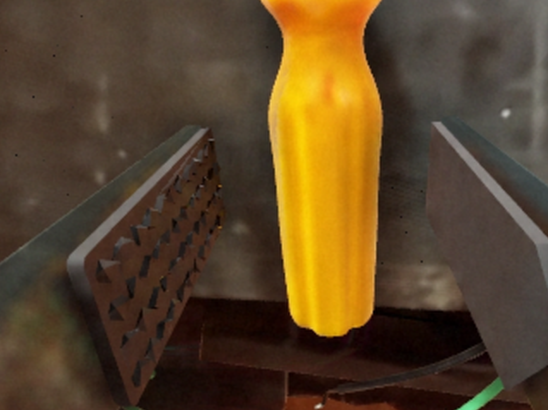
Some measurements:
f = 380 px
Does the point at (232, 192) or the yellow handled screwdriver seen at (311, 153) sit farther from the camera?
The point at (232, 192)
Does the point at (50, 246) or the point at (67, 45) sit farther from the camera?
The point at (67, 45)
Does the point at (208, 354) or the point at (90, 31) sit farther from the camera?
The point at (208, 354)
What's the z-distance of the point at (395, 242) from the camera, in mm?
110 mm
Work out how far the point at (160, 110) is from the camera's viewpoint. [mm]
101 mm
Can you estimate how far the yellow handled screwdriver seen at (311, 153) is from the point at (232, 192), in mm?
41 mm
